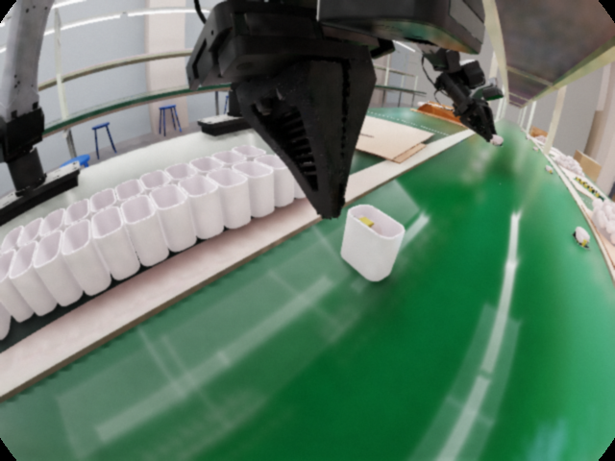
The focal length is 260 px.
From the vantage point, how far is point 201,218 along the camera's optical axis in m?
0.20

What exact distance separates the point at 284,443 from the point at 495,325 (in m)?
0.17

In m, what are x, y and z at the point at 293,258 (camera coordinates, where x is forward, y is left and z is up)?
(0.207, 0.011, -0.023)

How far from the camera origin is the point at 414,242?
23.4 cm

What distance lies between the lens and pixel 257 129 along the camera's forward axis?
0.13m

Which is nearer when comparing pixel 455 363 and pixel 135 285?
pixel 455 363

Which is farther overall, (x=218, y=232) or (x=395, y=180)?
(x=395, y=180)

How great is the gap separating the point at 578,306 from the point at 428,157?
1.246 ft

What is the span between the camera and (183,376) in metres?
0.12

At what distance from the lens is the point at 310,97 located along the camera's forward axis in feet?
0.30

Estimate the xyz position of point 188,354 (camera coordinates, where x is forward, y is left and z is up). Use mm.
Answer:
(129, 71, -75)

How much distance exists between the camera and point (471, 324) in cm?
15.5

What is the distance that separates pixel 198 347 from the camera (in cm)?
13.5

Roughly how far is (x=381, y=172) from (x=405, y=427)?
32.8cm

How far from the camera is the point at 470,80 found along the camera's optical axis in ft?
1.54

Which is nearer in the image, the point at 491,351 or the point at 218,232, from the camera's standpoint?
the point at 491,351

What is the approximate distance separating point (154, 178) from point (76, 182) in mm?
228
